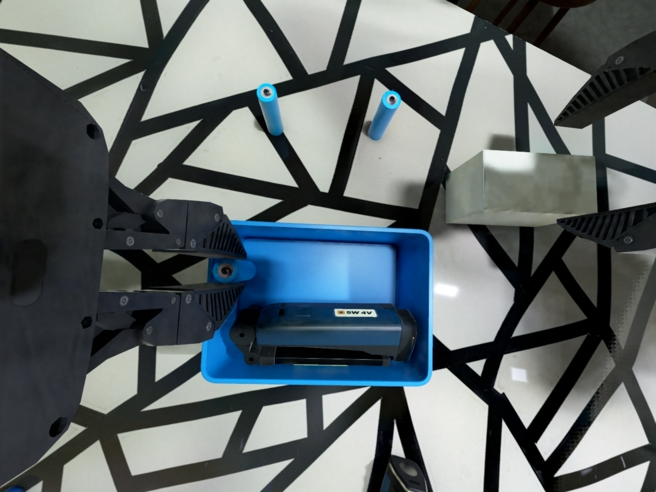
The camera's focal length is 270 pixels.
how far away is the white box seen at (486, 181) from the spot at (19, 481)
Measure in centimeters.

54.9cm

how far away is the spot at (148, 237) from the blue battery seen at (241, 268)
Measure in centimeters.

10.5cm

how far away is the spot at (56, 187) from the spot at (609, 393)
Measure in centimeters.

50.3cm

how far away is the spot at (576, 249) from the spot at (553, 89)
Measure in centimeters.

20.3cm

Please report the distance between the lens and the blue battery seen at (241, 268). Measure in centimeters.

20.8cm

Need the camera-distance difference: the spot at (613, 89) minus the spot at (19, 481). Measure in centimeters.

-8.6cm

